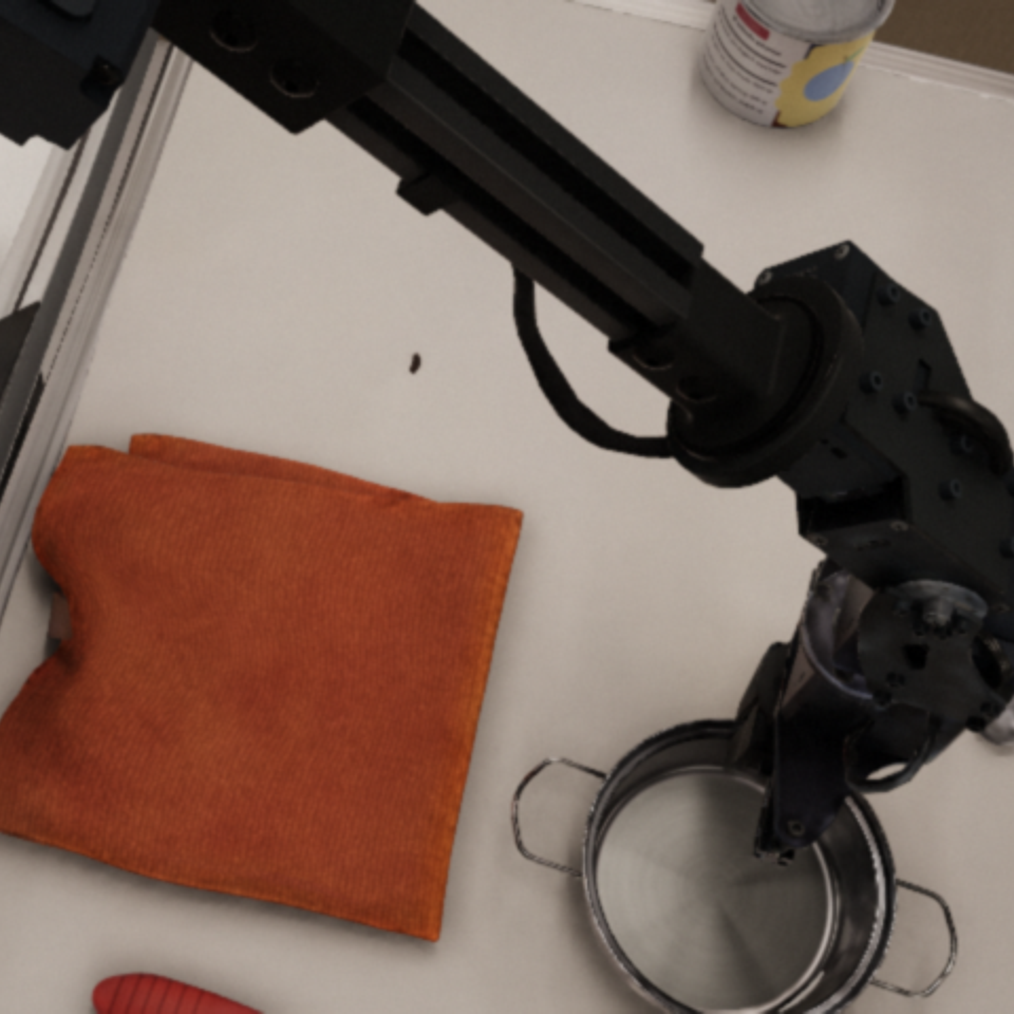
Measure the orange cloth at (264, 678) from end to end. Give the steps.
Physical span ≈ 14.7 cm
Opposite edges: (46, 631), (477, 725)
Span in pixels = √((477 − 46)² + (725 − 631)²) = 441 px
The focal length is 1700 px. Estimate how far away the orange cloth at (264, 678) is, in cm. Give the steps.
Distance = focal length × physical span / span in pixels = 1700 × 14.7 / 441 = 56.7 cm
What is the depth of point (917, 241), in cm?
67.6
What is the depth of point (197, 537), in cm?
58.5
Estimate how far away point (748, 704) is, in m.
0.544
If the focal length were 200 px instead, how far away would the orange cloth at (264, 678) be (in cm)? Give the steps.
Distance = focal length × physical span / span in pixels = 200 × 14.7 / 441 = 6.7 cm
